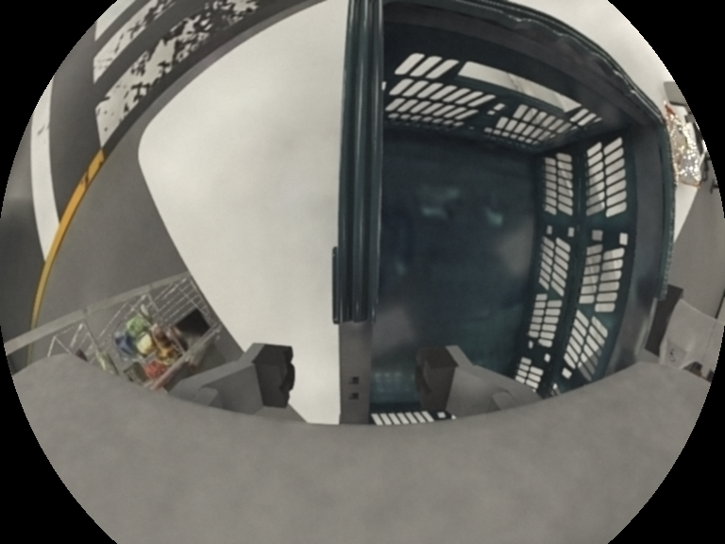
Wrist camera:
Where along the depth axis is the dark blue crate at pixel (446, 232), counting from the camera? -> 222 mm
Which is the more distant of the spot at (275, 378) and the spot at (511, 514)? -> the spot at (275, 378)
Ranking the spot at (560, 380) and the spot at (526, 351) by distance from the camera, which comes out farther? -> the spot at (526, 351)
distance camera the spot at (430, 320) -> 238 mm
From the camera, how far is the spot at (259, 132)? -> 203 mm
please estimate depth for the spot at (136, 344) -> 565 mm
